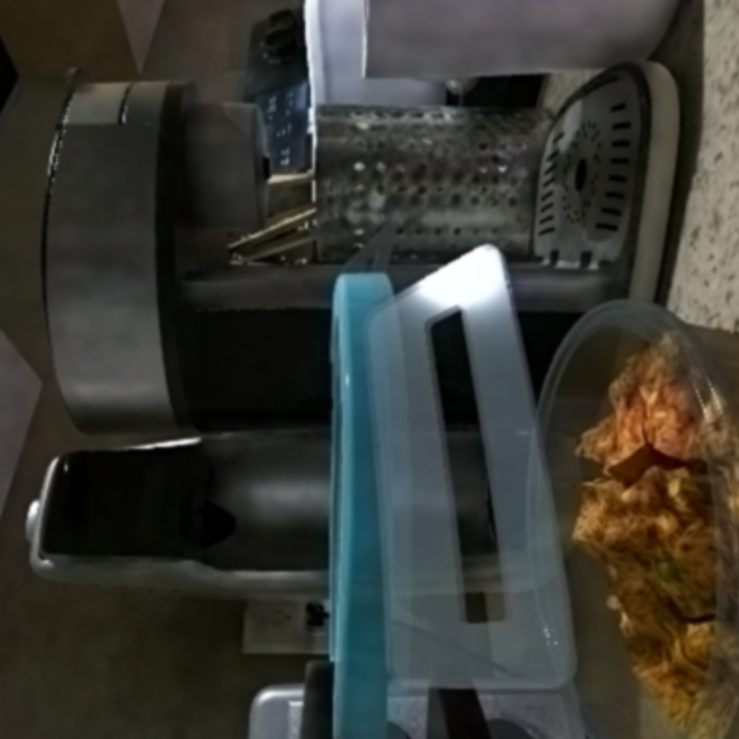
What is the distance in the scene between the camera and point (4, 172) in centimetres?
106.3

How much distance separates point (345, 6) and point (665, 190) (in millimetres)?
384

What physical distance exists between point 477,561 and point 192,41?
4.445ft

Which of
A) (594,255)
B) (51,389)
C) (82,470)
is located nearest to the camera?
(594,255)

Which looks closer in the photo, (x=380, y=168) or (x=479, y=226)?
(x=479, y=226)

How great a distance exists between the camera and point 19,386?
726 millimetres

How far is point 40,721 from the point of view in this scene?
52.6 cm

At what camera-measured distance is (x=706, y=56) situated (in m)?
0.282

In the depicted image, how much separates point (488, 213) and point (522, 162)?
0.131 feet

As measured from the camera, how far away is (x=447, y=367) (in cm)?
31.0

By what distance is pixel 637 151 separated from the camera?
29.3cm

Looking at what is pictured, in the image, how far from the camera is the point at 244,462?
47.6cm

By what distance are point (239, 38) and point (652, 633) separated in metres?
1.465

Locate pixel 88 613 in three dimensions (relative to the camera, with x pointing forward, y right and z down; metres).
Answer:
(0.595, -0.318, 0.277)

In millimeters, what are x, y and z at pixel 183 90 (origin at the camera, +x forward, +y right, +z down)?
(324, -100, -144)

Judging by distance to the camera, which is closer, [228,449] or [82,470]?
[82,470]

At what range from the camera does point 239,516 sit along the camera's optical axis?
1.572ft
